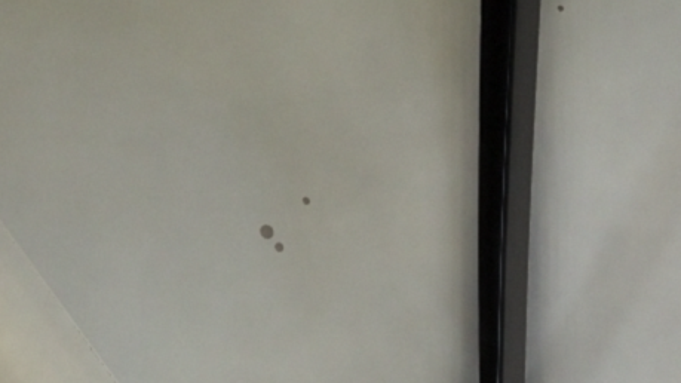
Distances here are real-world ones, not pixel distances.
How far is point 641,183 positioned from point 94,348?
0.253 feet

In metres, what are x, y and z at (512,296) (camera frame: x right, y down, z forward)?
(0.021, 0.013, 0.159)

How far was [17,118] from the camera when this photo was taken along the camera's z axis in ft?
0.594

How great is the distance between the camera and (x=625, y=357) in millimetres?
173

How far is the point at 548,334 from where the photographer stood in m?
0.174

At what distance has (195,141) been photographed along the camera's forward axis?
17.9cm

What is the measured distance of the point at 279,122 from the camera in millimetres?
179

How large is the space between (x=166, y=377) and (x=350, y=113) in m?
0.043

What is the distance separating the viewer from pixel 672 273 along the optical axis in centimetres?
17.4

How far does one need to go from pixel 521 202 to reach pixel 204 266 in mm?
47

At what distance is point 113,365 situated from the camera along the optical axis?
178 millimetres

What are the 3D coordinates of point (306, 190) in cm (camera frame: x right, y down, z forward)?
(-0.5, 0.0, 17.8)

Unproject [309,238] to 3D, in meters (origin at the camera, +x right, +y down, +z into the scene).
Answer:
(-0.004, 0.006, 0.177)

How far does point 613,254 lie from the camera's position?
175 millimetres

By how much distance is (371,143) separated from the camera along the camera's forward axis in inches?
6.99
